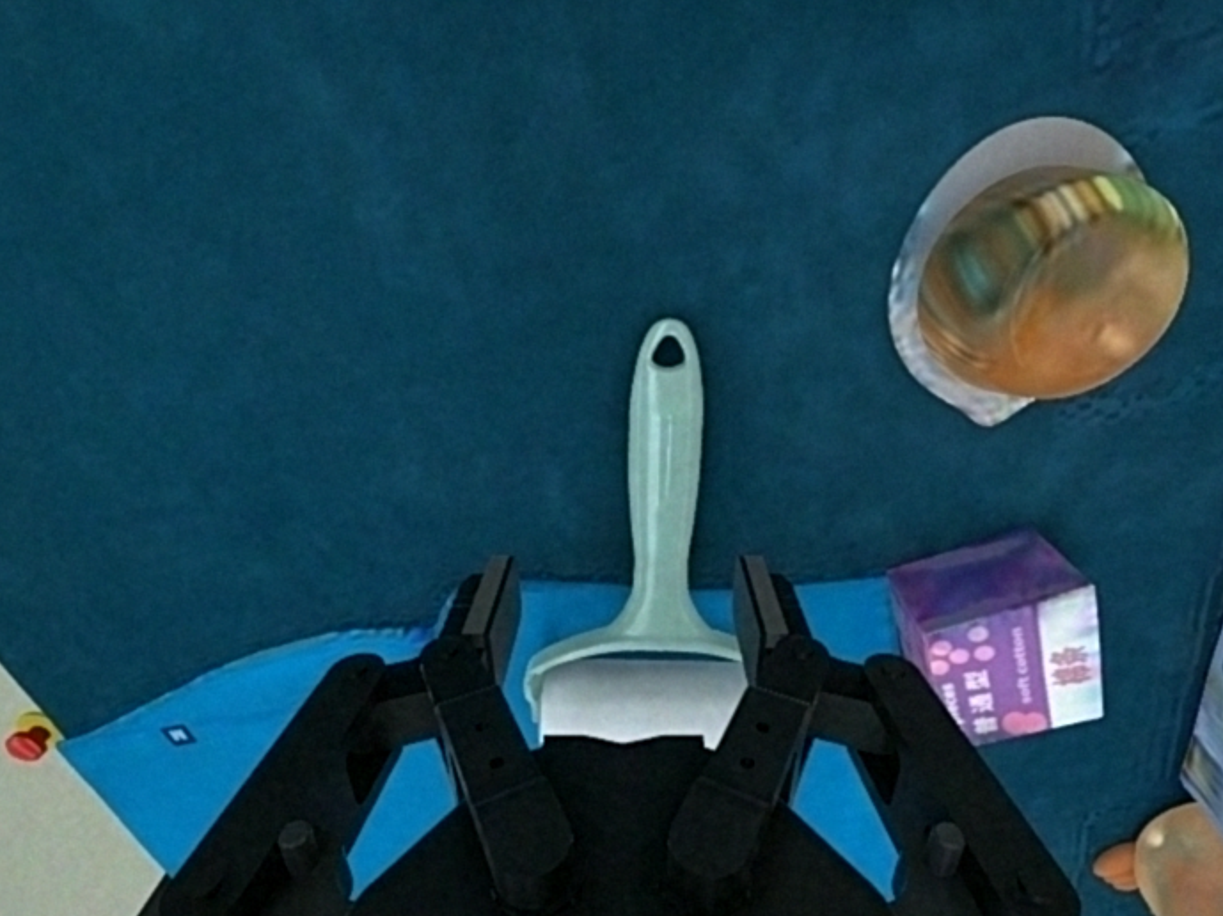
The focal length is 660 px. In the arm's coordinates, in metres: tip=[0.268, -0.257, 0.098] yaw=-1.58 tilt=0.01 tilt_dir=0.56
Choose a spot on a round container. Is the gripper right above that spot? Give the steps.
Round container: pixel (993, 277)
Where the gripper would land: (629, 472)
Error right in the picture: about 0.110 m
Error up in the picture: about 0.077 m
Picture right, in the arm's axes = (cos(yaw), sin(yaw)) = (cos(-1.58), sin(-1.58)) = (-0.009, -1.000)
Picture up, in the arm's axes = (-sin(yaw), cos(yaw)) = (1.000, -0.009)
Move = error right * picture right + error up * picture up = 0.110 * (-0.009, -1.000) + 0.077 * (1.000, -0.009) = (0.076, -0.111) m
New position = tip + move = (0.268, -0.257) + (0.076, -0.111) = (0.344, -0.368) m
Length of the move = sqrt(0.076^2 + (-0.111)^2) = 0.135 m
Lined up (within 0.02 m)? 0.135 >= 0.02, so no
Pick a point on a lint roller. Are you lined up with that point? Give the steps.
Lint roller: pixel (597, 709)
Where the gripper would land: (629, 472)
Error right in the picture: about -0.013 m
Error up in the picture: about -0.098 m
Picture right, in the arm's axes = (cos(yaw), sin(yaw)) = (cos(-1.58), sin(-1.58)) = (-0.009, -1.000)
Picture up, in the arm's axes = (-sin(yaw), cos(yaw)) = (1.000, -0.009)
Move = error right * picture right + error up * picture up = -0.013 * (-0.009, -1.000) + (-0.098) * (1.000, -0.009) = (-0.098, 0.014) m
New position = tip + move = (0.268, -0.257) + (-0.098, 0.014) = (0.170, -0.243) m
Length of the move = sqrt((-0.098)^2 + 0.014^2) = 0.099 m
Lined up (within 0.02 m)? 0.099 >= 0.02, so no
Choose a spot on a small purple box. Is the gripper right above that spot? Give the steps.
Small purple box: pixel (1014, 679)
Where the gripper would land: (629, 472)
Error right in the picture: about 0.155 m
Error up in the picture: about -0.075 m
Picture right, in the arm's axes = (cos(yaw), sin(yaw)) = (cos(-1.58), sin(-1.58)) = (-0.009, -1.000)
Picture up, in the arm's axes = (-sin(yaw), cos(yaw)) = (1.000, -0.009)
Move = error right * picture right + error up * picture up = 0.155 * (-0.009, -1.000) + (-0.075) * (1.000, -0.009) = (-0.076, -0.154) m
New position = tip + move = (0.268, -0.257) + (-0.076, -0.154) = (0.192, -0.411) m
Length of the move = sqrt((-0.076)^2 + (-0.154)^2) = 0.172 m
Lined up (within 0.02 m)? 0.172 >= 0.02, so no
